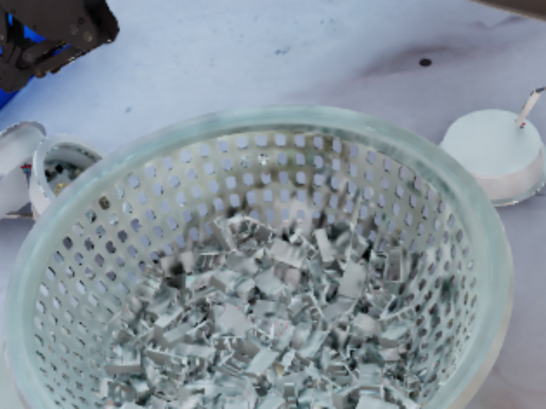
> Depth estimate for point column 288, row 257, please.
735 millimeters
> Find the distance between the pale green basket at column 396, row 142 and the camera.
705 millimeters
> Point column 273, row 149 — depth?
733 millimeters
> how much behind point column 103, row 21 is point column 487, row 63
142 millimeters
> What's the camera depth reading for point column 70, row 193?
711 millimeters
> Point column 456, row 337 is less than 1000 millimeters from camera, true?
Yes
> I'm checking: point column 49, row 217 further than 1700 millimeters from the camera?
No
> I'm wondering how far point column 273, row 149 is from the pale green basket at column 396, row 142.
73 millimeters
